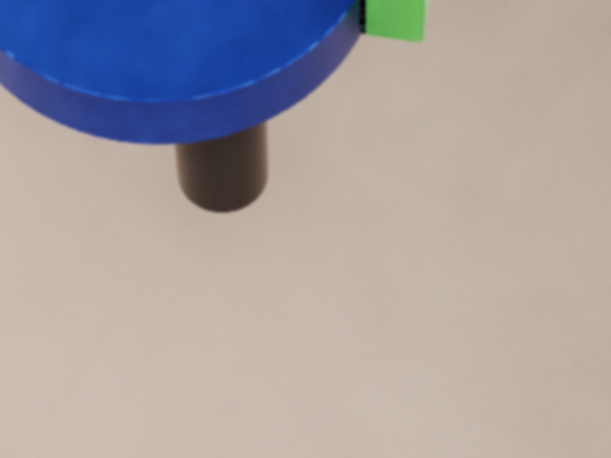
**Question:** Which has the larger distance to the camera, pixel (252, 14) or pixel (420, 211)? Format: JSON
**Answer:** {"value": "pixel (420, 211)"}

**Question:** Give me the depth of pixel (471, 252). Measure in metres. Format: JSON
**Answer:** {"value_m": 0.495}

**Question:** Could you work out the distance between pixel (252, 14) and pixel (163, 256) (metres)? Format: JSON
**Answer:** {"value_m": 0.106}

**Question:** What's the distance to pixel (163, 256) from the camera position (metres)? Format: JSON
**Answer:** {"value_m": 0.491}

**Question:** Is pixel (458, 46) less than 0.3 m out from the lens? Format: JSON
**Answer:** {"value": false}

